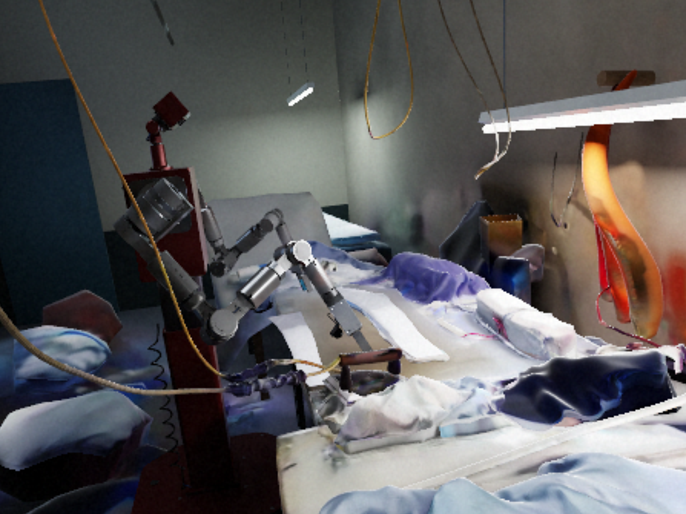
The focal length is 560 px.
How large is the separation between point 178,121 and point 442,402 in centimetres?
100.5

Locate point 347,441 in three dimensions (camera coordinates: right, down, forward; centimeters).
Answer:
(0.7, 35.8, 105.6)

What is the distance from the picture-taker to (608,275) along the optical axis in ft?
5.053

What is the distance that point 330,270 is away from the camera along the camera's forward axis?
7.821 feet

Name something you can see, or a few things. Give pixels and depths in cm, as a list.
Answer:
- long white ruler [639,413]: 103.7 cm
- crumpled white cloth [408,422]: 110.3 cm
- dark navy garment [605,384]: 115.1 cm

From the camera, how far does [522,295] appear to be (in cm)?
194.8

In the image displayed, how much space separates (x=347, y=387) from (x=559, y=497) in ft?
1.941

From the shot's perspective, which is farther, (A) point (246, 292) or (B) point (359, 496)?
(A) point (246, 292)

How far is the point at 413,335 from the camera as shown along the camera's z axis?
1.646m

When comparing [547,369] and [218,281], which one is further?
[218,281]

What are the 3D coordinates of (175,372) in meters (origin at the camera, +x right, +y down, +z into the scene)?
(-0.500, 0.345, 1.621)

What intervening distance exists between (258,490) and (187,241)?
804mm

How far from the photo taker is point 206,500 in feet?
5.407

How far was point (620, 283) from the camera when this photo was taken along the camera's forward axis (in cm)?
151.3

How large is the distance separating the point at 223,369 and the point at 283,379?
4.912ft

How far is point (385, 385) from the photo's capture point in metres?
1.267

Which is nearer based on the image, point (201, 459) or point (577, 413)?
point (577, 413)

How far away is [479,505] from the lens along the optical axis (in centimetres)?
72.5
